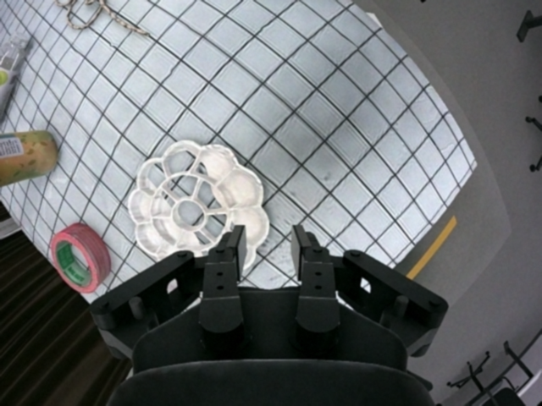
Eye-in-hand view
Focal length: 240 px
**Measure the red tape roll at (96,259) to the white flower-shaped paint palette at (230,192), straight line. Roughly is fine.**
Approximately 22 centimeters

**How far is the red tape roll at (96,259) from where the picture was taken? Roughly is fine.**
Approximately 26 centimeters

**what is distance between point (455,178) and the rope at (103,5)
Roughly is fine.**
Approximately 57 centimeters

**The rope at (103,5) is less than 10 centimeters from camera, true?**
Nope

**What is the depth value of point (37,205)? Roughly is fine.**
Approximately 27 centimeters

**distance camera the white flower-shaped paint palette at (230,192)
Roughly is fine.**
Approximately 27 centimeters

